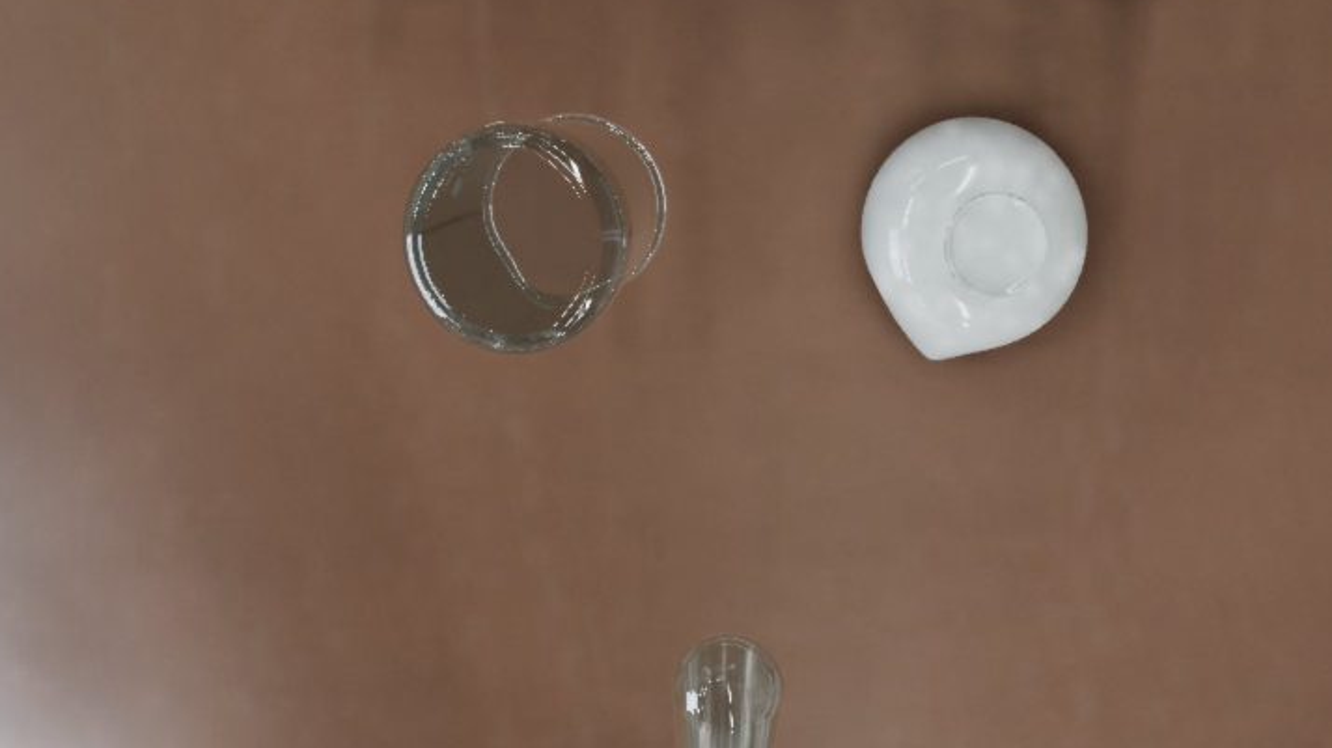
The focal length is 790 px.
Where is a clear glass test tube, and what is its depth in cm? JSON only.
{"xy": [726, 670], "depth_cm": 11.6}
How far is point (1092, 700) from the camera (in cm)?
28.0
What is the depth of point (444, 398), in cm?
24.7
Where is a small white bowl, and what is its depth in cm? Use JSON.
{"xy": [997, 219], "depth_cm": 19.5}
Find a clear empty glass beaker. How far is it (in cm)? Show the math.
Position in the image: (484, 263)
Edges: (449, 141), (611, 304)
Span in pixels = √((611 - 449)² + (304 - 141)²) = 230 px
True span ≈ 4.8 cm
Distance from the camera = focal length · true span / span in pixels = 790 · 4.8 / 230 = 16.5 cm
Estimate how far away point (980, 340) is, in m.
0.212
